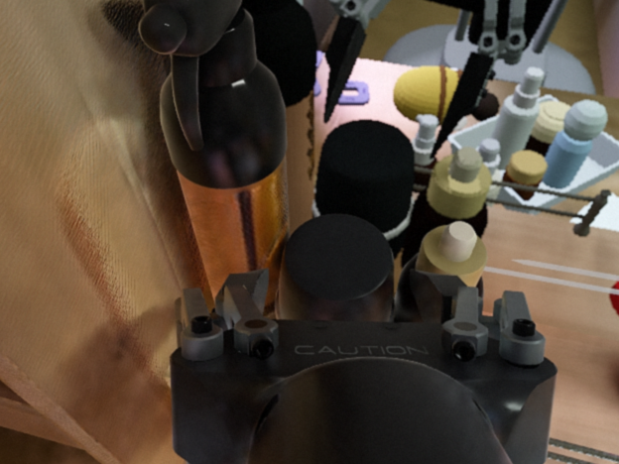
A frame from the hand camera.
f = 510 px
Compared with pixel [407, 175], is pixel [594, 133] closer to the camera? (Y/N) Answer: Y
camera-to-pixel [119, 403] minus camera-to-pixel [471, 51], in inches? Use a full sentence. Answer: The depth gap between pixel [471, 51] and the farther pixel [119, 403] is 2.1 in.
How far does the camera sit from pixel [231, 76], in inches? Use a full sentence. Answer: Pixel [231, 76] has a depth from the camera of 7.0 in.
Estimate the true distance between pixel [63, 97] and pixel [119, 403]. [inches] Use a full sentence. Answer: The vector from pixel [63, 97] to pixel [119, 403] has a length of 5.8 in.
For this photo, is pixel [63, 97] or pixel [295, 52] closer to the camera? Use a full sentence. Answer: Out of pixel [63, 97] and pixel [295, 52], closest to the camera is pixel [63, 97].
